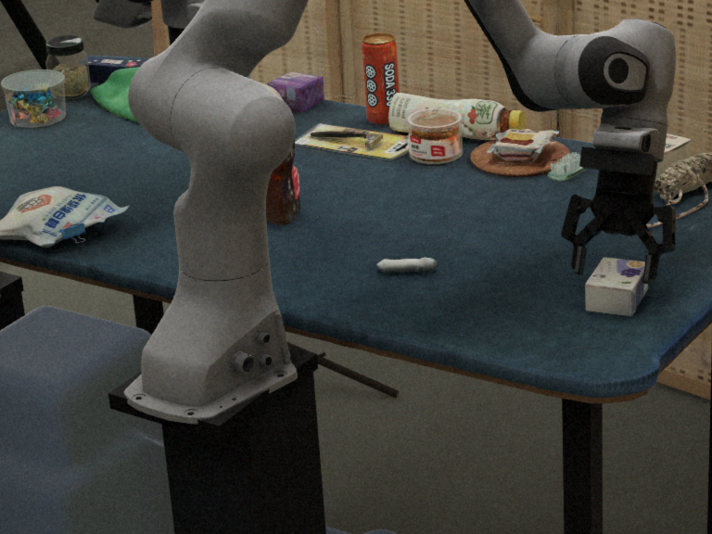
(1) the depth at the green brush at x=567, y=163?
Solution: ~2.82 meters
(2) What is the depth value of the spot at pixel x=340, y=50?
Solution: ~3.89 meters
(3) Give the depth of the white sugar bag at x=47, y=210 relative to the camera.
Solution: ~2.72 meters
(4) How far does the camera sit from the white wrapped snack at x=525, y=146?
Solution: ~2.86 meters
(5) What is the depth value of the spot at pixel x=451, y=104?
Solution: ~2.99 meters
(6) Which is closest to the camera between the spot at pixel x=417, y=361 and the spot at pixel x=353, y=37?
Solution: the spot at pixel x=417, y=361
